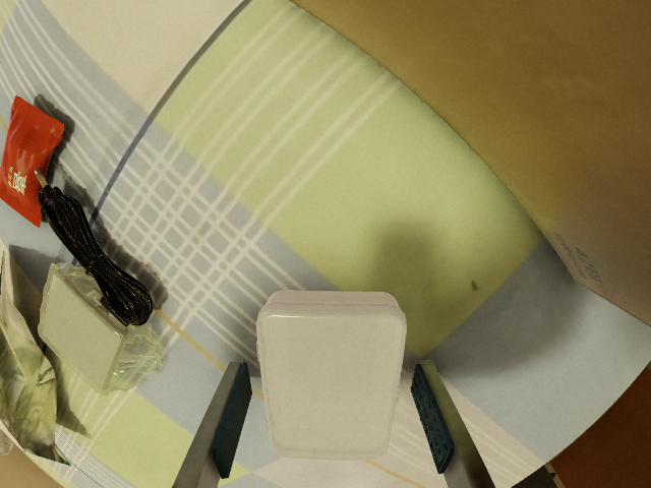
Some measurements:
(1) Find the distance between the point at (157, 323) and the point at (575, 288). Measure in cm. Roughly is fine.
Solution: 23
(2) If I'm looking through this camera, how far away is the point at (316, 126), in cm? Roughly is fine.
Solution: 12
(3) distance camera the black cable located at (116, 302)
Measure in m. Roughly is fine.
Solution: 0.13
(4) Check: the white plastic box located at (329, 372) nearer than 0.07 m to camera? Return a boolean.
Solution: false
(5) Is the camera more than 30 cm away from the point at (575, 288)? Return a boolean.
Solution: false
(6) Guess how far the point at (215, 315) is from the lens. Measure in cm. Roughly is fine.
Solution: 14
